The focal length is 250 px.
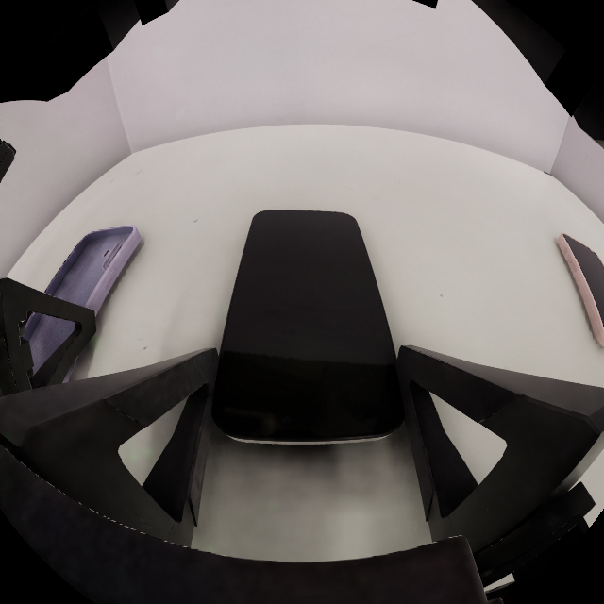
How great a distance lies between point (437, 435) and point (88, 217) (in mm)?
394

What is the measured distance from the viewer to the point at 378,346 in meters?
0.099

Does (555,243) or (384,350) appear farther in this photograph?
(555,243)

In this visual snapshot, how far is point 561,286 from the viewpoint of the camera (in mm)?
133

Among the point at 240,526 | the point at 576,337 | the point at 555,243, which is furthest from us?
the point at 555,243

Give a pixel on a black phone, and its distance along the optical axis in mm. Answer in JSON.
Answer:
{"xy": [321, 354], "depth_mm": 96}

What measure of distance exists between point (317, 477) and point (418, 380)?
0.052 metres

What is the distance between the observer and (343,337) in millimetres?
102

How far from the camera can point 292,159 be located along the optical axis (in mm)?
272

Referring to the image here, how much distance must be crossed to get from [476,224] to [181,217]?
26.2 cm

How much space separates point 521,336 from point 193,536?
193 millimetres

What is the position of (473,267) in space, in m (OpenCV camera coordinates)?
(0.119, -0.024, 0.146)

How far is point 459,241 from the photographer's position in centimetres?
16.4

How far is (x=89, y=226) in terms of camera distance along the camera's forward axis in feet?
0.706

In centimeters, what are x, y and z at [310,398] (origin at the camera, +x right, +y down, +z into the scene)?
(0.3, 3.4, 8.4)

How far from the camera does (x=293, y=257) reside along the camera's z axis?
0.134 m

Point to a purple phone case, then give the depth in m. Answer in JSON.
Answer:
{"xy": [92, 270], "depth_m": 0.150}

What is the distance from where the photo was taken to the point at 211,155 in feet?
1.020

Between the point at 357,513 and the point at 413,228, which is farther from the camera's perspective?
the point at 413,228

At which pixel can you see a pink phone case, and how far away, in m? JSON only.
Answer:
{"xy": [568, 257], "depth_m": 0.147}
